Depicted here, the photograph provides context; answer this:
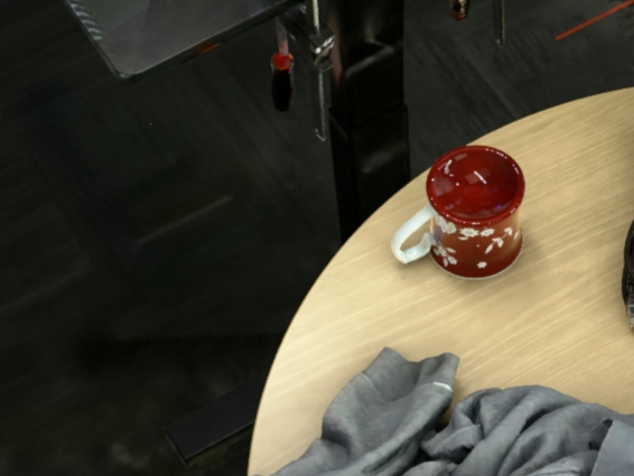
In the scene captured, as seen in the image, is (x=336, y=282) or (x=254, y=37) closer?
(x=336, y=282)

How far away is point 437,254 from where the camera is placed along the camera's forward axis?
2108mm

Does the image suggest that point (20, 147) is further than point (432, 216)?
Yes

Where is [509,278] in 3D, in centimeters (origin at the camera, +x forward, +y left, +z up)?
(210.2, -18.3, -3.8)

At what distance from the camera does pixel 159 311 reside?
298.9 cm

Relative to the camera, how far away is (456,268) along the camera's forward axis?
209.9 centimetres

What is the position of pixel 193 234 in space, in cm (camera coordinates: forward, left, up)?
(305.4, 17.1, 0.5)

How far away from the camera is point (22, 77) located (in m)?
3.223

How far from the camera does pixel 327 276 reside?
211.5 cm

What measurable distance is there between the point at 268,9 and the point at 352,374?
0.349 metres

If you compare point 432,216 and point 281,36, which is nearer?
point 432,216

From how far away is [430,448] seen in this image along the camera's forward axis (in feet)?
6.374

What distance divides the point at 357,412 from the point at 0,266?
45.15 inches

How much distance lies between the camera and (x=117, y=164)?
10.263ft

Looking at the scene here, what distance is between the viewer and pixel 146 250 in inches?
119.88

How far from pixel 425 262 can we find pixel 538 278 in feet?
0.358

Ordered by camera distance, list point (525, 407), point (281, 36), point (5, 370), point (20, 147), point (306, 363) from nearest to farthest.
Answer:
1. point (525, 407)
2. point (306, 363)
3. point (281, 36)
4. point (5, 370)
5. point (20, 147)

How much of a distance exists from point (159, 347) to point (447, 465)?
3.555ft

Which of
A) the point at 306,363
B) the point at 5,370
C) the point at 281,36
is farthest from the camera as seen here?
the point at 5,370

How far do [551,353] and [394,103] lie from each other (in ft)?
1.564

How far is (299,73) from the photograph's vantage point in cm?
319.7

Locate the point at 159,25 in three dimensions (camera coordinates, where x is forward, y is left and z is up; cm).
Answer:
(205.7, 14.7, 19.8)

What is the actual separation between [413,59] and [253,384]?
0.625m
